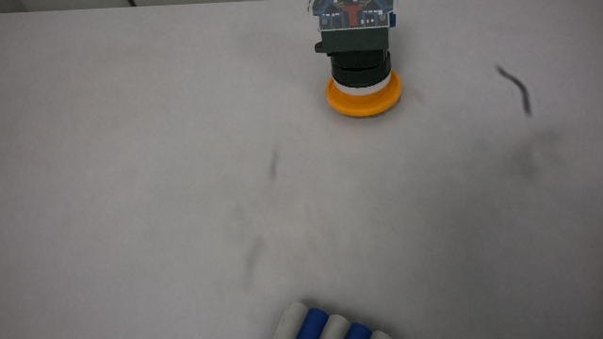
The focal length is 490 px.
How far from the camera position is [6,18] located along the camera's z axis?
418 mm

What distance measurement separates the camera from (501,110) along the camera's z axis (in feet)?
0.817

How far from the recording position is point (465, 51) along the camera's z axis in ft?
0.937

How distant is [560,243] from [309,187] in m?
0.109

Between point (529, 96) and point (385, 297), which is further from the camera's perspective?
point (529, 96)

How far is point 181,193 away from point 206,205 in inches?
0.69

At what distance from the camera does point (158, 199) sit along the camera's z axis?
24.8 cm

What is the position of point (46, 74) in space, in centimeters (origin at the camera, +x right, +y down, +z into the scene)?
(-18.0, -6.7, 34.6)

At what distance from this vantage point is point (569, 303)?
0.587 ft

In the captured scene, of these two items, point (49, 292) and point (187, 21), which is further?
point (187, 21)

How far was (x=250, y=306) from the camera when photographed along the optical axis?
0.655 ft

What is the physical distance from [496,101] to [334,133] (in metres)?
0.085

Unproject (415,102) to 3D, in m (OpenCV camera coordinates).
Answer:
(0.062, -0.036, 0.264)

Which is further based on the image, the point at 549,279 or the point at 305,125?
the point at 305,125

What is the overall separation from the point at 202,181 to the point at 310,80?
0.091 metres

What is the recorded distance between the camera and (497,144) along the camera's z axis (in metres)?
0.235

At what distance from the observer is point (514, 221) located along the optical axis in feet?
0.674

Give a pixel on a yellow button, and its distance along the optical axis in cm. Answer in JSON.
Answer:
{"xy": [350, 38], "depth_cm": 23.0}
